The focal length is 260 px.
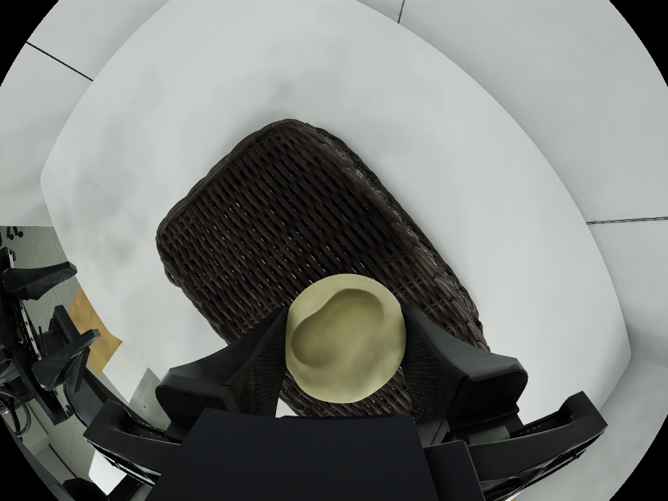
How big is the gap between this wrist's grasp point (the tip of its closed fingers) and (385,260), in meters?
0.05

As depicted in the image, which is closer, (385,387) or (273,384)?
(273,384)

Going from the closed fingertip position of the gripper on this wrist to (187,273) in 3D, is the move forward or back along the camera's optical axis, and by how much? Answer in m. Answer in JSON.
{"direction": "forward", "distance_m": 0.029}

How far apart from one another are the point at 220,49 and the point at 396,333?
38.1cm

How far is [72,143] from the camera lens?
0.25 m

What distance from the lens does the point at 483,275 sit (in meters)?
0.25

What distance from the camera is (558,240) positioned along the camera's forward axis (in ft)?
0.80

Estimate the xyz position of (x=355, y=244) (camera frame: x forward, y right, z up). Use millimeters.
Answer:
(155, 13, 4)

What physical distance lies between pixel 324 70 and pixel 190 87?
0.17 m

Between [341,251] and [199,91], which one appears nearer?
[341,251]

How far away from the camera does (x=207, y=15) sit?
0.798ft

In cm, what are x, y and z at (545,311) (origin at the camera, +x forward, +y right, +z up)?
(24.7, 27.3, -7.9)

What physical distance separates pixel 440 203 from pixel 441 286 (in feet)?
0.42

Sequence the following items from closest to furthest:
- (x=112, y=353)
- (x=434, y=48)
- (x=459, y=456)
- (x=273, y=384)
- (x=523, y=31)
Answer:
(x=459, y=456), (x=273, y=384), (x=523, y=31), (x=434, y=48), (x=112, y=353)

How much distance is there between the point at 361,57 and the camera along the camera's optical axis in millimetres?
243

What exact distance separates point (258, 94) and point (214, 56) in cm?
10.7

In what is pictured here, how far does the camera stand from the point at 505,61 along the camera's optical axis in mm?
186

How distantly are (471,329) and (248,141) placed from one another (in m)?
0.19

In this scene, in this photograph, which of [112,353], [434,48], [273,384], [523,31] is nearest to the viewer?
[273,384]

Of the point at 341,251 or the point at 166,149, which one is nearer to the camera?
the point at 341,251

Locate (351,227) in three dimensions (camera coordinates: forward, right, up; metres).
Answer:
(0.156, 0.011, 0.014)

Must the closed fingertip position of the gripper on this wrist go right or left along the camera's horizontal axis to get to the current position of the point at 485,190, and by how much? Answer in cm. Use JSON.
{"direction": "right", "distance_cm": 16.4}

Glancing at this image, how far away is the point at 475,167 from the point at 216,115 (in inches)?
11.79

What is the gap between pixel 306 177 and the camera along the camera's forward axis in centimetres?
15.7

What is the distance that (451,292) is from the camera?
5.78 inches

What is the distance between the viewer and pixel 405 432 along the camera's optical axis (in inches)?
0.97

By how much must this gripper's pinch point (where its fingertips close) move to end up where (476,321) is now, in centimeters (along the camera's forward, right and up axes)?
(4.1, 10.1, -1.8)
